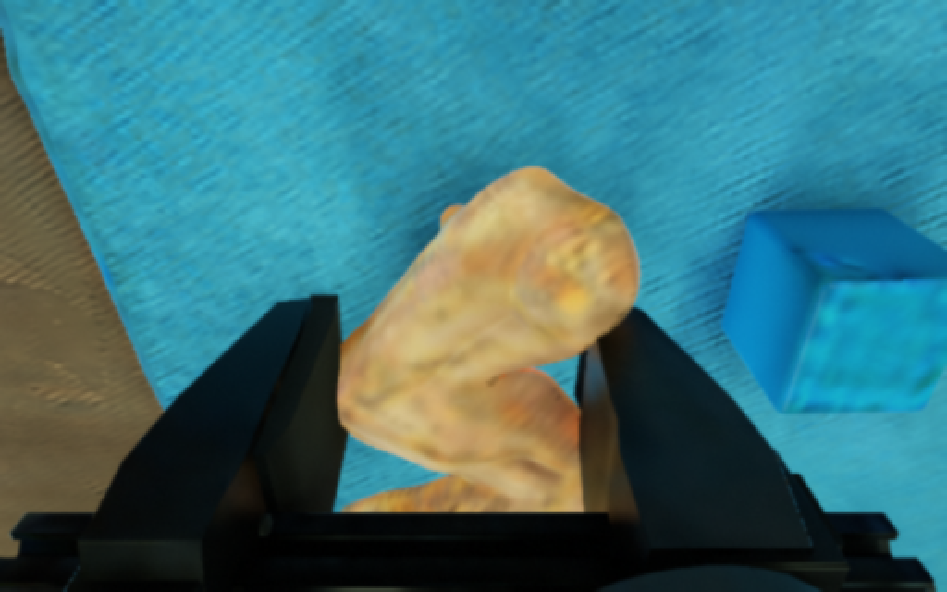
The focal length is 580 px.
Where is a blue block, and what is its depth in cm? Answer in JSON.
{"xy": [872, 350], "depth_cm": 10.1}
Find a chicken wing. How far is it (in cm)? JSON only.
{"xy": [515, 295], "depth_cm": 8.0}
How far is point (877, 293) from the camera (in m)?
0.10
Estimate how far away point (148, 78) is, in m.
0.10
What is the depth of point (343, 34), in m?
0.10
